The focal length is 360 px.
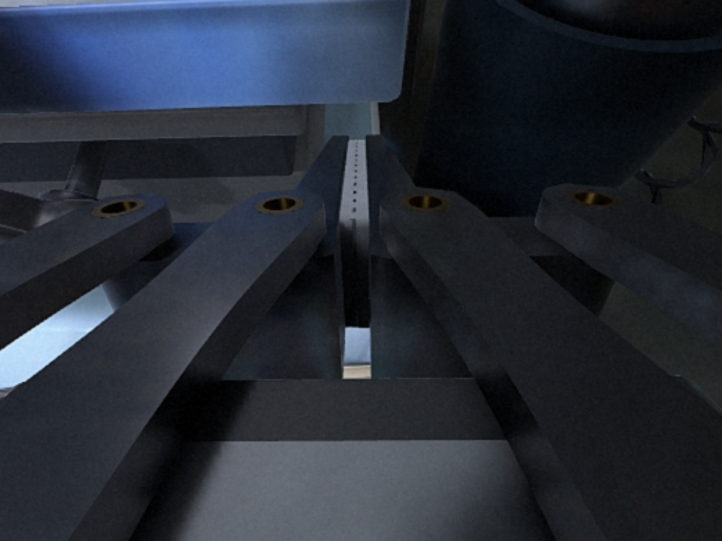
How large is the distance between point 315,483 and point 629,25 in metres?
0.199

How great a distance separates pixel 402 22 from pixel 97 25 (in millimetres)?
69

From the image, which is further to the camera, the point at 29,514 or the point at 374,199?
the point at 374,199

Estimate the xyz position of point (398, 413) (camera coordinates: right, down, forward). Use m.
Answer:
(0.003, 0.010, 0.024)

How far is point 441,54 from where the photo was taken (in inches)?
8.56

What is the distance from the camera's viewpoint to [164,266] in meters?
0.043

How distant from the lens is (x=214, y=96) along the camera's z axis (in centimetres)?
9.9

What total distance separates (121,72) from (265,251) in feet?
0.299

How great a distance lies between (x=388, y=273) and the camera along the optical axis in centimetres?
4.3

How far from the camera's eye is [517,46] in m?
0.164

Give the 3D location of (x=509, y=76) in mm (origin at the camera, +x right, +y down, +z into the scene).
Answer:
(70, -92, 176)

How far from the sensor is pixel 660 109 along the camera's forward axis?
0.557 feet

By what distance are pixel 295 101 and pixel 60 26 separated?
0.176 ft

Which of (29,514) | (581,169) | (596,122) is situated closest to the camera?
(29,514)

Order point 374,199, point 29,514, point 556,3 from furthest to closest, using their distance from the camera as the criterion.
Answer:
point 556,3, point 374,199, point 29,514

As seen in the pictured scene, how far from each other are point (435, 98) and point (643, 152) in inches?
4.77

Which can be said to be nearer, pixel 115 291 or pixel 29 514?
pixel 29 514

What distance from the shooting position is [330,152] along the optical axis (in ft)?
0.275

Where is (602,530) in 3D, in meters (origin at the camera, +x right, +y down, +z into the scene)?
(0.010, 0.010, 0.014)

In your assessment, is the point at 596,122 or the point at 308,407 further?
the point at 596,122

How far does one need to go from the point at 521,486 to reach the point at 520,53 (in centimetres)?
19.2

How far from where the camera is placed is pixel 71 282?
0.034 meters

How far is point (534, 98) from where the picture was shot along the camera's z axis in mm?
176
